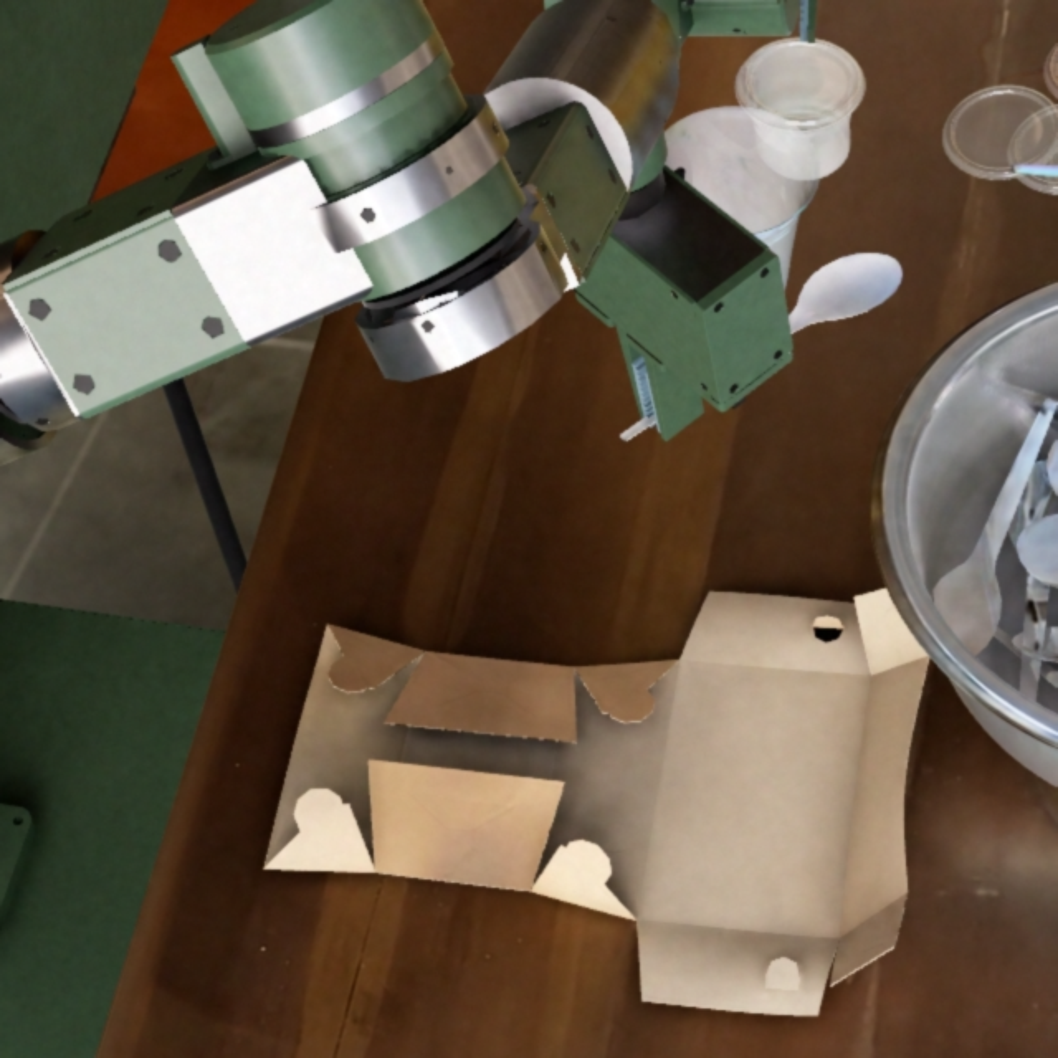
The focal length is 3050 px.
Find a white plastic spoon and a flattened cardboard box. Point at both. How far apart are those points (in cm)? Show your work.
White plastic spoon: at (867, 271), depth ≈ 148.4 cm
Flattened cardboard box: at (607, 791), depth ≈ 145.4 cm
Difference across the image ≈ 28.1 cm
Depth difference = 148.4 - 145.4 = 3.0 cm
Straight-line distance = sqrt(difference across the image^2 + depth difference^2) = sqrt(28.1^2 + 3.0^2) = 28.3 cm
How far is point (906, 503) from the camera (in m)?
1.401
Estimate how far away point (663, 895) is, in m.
1.418
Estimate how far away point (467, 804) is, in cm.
143.3
